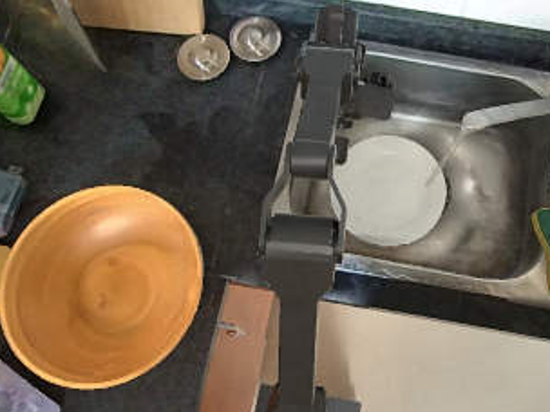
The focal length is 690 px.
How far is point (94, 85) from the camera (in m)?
1.099
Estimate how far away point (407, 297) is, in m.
0.978
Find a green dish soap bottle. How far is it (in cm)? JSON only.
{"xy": [6, 89], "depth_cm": 98.3}
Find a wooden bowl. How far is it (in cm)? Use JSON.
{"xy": [93, 255], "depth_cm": 97.1}
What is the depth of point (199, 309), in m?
0.970
